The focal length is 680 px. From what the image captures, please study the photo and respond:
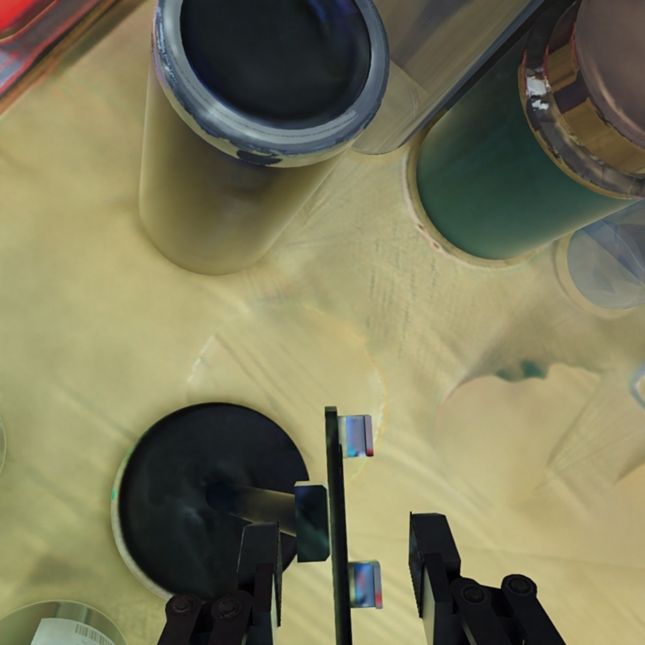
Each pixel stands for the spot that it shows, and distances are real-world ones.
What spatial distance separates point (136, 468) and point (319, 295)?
5.21 inches

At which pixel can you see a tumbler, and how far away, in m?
[244,205], 0.249 m

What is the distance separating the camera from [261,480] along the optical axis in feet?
1.12

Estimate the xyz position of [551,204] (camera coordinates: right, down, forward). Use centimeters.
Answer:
(11.0, -5.7, 32.4)

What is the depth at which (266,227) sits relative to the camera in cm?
28.2

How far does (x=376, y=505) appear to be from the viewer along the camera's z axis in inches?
14.38

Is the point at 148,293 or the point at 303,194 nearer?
the point at 303,194

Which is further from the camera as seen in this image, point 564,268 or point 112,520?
point 564,268

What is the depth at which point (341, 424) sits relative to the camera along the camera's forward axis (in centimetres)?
25.6

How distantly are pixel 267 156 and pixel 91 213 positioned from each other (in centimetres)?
17.5

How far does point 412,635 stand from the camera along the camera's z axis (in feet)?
1.18

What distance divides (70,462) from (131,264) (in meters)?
0.10

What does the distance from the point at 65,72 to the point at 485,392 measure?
29.1 centimetres

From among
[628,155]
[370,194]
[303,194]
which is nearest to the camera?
[303,194]

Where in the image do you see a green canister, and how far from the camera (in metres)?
(468, 167), 0.349 metres

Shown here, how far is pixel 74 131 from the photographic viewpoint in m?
0.35

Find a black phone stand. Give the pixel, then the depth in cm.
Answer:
(164, 484), 32.8 cm

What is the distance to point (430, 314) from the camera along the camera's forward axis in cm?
39.4

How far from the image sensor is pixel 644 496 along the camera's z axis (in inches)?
16.33

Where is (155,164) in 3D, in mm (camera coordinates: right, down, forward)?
(-64, -61, 260)
